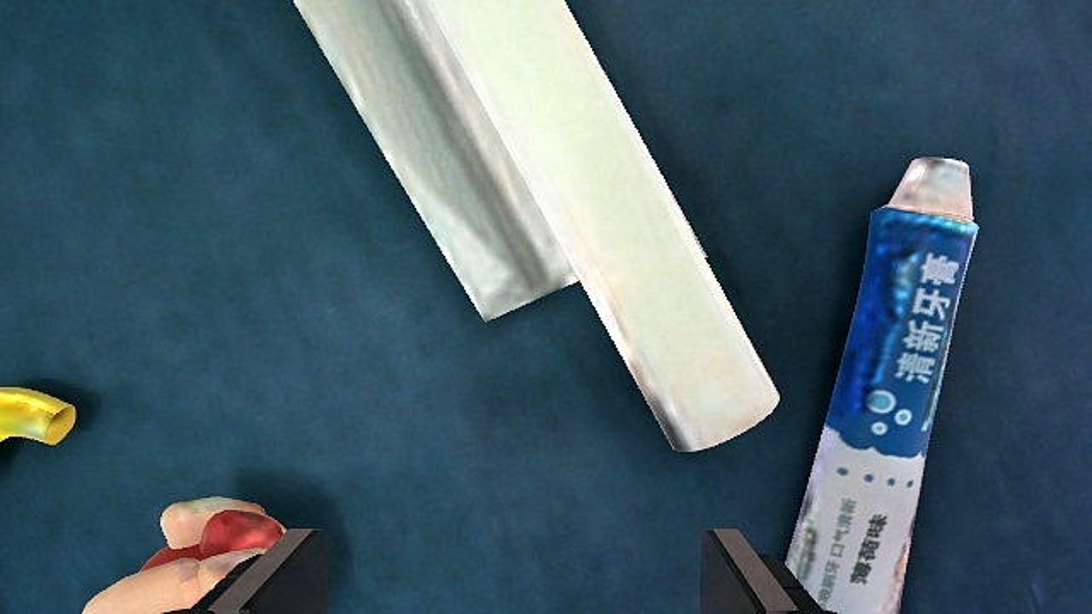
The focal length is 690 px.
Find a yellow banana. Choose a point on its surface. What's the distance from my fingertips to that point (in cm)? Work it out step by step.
Where the fingertips would meet: pixel (514, 568), depth ≈ 14.7 cm
Yellow banana: pixel (14, 415), depth ≈ 24.6 cm
Ahead = object depth - fingertip depth = 24.6 - 14.7 = 9.9 cm
Right of the fingertips ≈ -18.3 cm
Down from the fingertips ≈ -1.7 cm
Straight-line distance = sqrt(ahead^2 + right^2 + down^2) = sqrt(9.9^2 + (-18.3)^2 + (-1.7)^2) = 20.9 cm
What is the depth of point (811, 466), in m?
0.271
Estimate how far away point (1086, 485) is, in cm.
27.2
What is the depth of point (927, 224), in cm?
23.7
